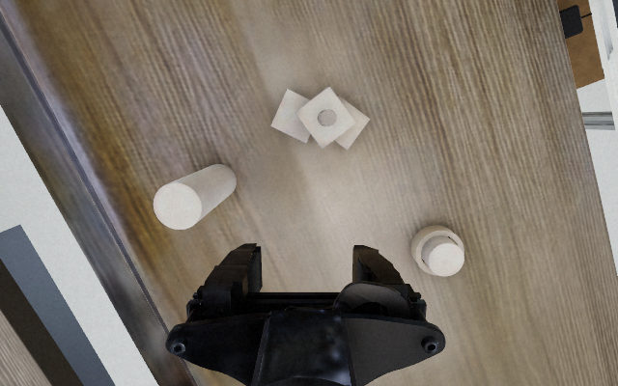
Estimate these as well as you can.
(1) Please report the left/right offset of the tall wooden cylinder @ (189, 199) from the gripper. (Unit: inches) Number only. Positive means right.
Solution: -2.8
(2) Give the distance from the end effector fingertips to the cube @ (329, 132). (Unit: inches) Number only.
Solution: 3.5
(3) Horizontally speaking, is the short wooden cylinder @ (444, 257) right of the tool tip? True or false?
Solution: true
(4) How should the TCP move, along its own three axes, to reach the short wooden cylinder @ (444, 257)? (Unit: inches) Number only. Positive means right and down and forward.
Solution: (4.3, 1.2, 3.1)
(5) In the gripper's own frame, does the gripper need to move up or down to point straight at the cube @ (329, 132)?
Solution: up
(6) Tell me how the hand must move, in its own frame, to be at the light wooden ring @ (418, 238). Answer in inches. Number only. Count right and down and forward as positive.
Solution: (3.7, 0.9, 4.0)
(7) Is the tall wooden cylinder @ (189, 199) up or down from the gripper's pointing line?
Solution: up
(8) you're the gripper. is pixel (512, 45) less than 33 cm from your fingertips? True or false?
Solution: true
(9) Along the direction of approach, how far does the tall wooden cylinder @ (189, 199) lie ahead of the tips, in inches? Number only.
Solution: 0.9
